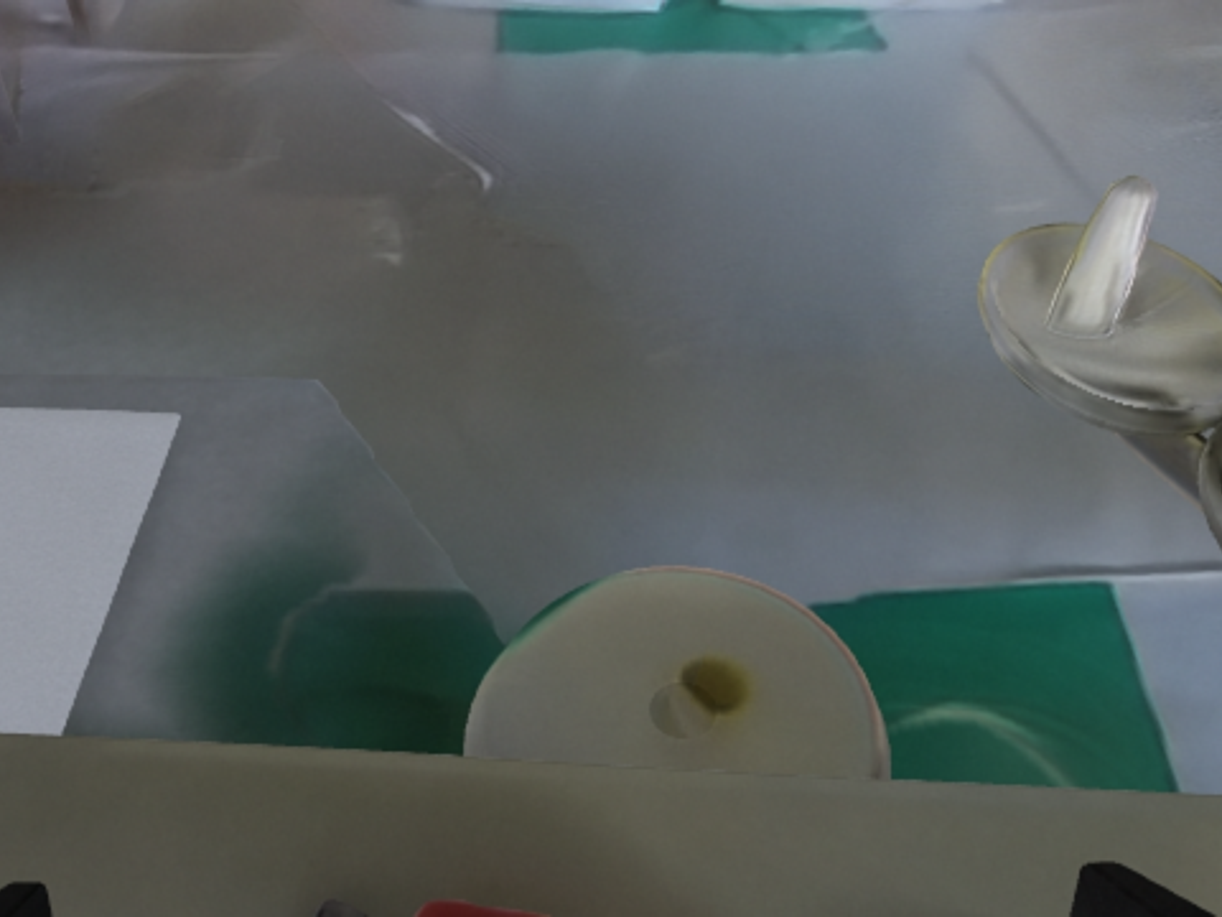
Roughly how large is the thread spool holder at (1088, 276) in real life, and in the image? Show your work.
True size ≈ 6.4 cm
Edge pixels: (1075, 338), (1135, 176)
Size in pixels = √((1135 - 1075)² + (338 - 176)²) = 173 px
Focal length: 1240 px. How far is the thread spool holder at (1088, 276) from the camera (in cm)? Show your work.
Depth = focal length × true size / size in pixels = 1240 × 6.4 / 173 = 45.9 cm
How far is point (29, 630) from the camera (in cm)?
97.3
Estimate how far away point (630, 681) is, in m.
0.576
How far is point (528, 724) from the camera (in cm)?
56.1
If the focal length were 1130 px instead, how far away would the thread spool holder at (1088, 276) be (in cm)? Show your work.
Depth = focal length × true size / size in pixels = 1130 × 6.4 / 173 = 41.8 cm
